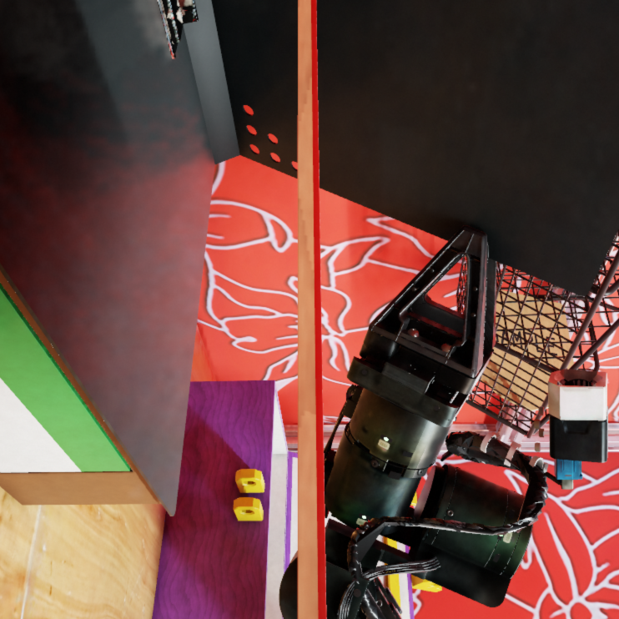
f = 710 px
depth from camera for the black wire basket at pixel (599, 294)
(Unit: centimetres) -> 43.8 centimetres
Which one's nearer, the point at (292, 601) or the thin flat board at pixel (312, 329)? -> the thin flat board at pixel (312, 329)
What's the distance from my viewpoint to the point at (355, 445), in centimetres? -> 44.6 centimetres
